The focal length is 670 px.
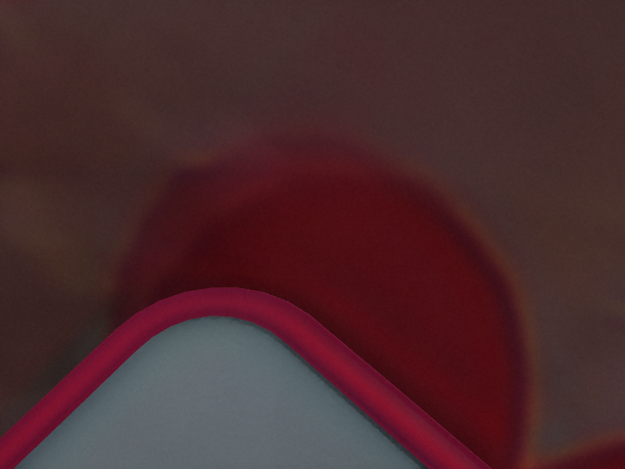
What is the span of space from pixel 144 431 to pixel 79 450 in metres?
0.01

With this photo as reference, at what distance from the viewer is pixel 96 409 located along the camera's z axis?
129 millimetres

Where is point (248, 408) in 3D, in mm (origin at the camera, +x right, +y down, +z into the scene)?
(-12, 34, 130)

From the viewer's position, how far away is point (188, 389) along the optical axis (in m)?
0.13

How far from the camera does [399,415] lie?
12.7cm

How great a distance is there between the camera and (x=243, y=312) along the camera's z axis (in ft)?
0.45

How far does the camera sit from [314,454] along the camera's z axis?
0.415 ft

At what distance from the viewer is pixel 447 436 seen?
0.13 m

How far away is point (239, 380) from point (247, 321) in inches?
0.48

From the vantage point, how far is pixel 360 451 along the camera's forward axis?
12.7cm

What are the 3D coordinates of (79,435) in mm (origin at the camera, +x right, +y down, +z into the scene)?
(-44, 38, 127)

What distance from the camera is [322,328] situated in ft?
0.44

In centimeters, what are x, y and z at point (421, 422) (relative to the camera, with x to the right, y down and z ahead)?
(2.1, 3.6, 12.7)

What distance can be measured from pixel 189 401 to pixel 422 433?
0.04 metres

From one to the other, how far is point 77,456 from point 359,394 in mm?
54

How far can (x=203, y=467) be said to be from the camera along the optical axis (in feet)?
0.41

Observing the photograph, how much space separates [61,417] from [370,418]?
0.06 metres

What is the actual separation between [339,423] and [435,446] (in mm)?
18
